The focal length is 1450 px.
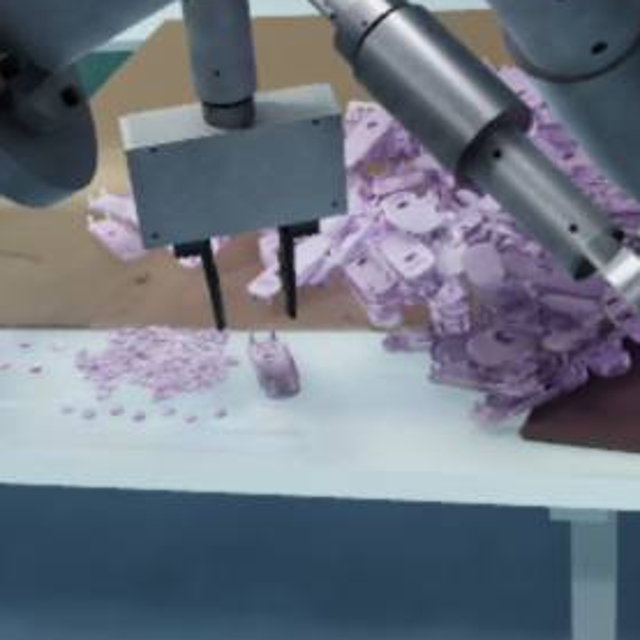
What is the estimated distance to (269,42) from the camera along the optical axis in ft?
5.940

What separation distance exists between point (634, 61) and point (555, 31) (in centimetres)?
4.5

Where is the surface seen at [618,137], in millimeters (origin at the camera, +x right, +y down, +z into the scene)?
(127, -77, 622)

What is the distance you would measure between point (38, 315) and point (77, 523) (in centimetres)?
106.6

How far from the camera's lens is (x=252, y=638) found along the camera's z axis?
1962 millimetres

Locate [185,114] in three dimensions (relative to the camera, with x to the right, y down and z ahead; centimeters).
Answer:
(-9.2, -14.0, 100.4)

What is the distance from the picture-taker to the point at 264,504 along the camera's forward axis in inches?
87.95

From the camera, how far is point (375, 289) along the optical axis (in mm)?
1148

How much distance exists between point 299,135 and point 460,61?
186mm

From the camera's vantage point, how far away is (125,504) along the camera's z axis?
7.451ft

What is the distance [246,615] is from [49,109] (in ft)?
5.034

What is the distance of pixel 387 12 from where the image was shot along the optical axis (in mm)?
860

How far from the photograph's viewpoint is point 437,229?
116.6 cm

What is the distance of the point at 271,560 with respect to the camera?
2.110 m
